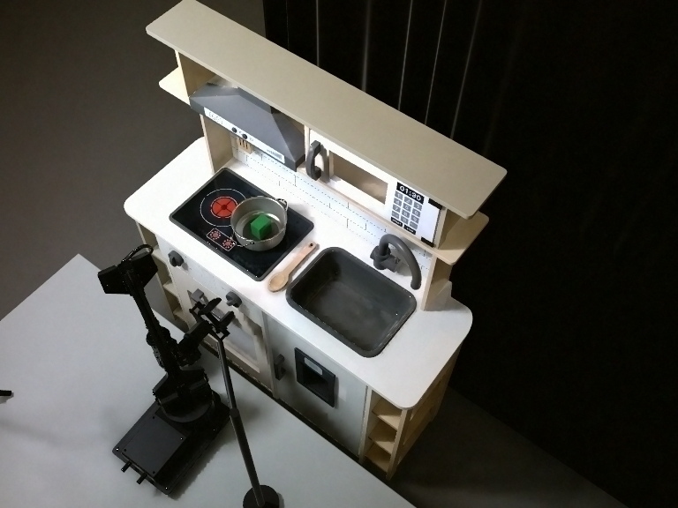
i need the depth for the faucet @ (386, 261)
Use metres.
1.51

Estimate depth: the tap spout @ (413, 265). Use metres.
1.40

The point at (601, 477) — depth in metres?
1.85

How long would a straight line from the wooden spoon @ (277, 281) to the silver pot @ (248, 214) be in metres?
0.19

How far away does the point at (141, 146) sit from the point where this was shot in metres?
2.45

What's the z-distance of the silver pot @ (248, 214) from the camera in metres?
1.60

